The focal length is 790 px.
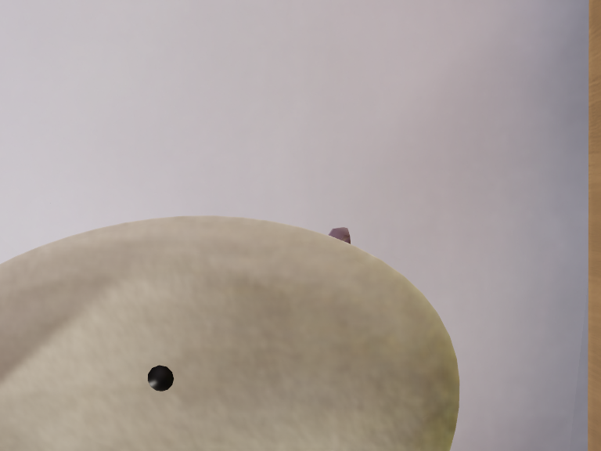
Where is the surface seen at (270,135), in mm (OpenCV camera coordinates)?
(-22, -65, 572)

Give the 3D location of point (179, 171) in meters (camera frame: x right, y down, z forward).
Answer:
(-0.087, -0.039, 0.568)

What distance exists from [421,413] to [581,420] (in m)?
0.542

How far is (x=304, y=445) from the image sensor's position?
9.7cm

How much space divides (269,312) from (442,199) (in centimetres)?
50.1

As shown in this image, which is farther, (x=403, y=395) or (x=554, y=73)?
(x=554, y=73)

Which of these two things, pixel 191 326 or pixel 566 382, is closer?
pixel 191 326

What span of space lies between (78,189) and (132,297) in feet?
1.616

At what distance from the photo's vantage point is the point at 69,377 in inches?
3.65

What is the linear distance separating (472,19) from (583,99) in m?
0.101

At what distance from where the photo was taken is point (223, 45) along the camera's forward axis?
0.568 meters

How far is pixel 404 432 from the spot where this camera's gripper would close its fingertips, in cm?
1.9

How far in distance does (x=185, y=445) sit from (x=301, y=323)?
2.0cm

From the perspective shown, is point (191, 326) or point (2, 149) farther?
point (2, 149)

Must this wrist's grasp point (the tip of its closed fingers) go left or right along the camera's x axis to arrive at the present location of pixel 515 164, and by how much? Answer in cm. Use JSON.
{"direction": "right", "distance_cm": 16.3}

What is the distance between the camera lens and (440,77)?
0.580m

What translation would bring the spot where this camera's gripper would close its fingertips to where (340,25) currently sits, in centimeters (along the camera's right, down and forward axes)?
(3.4, -17.2, 47.8)

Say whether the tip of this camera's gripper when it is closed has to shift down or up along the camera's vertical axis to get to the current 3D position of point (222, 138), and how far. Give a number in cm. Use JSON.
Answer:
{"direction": "up", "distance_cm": 9.0}

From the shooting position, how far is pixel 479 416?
0.588 metres

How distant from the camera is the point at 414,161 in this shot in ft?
1.903

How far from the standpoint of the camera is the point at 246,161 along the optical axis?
22.50 inches

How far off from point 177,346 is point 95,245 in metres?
0.016

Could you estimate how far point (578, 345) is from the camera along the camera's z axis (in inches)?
23.31

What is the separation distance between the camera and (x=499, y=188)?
0.585 meters

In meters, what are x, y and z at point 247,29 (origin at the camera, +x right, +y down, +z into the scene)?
(-0.038, -0.141, 0.569)
